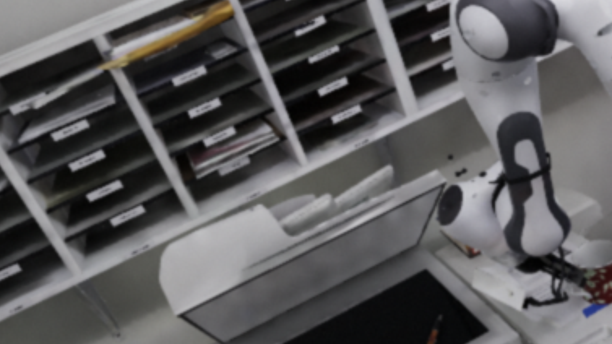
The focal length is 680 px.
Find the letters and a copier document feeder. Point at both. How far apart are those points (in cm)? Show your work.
Letters: at (132, 41), depth ≈ 120.7 cm
Copier document feeder: at (293, 266), depth ≈ 128.9 cm
Gap in the image plane ≈ 48.8 cm
Depth gap = 128.9 - 120.7 = 8.2 cm
Straight-line distance = sqrt(gap in the image plane^2 + depth gap^2) = sqrt(48.8^2 + 8.2^2) = 49.5 cm
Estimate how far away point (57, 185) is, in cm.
141.6
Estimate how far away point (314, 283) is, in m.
1.53
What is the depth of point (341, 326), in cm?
154.7
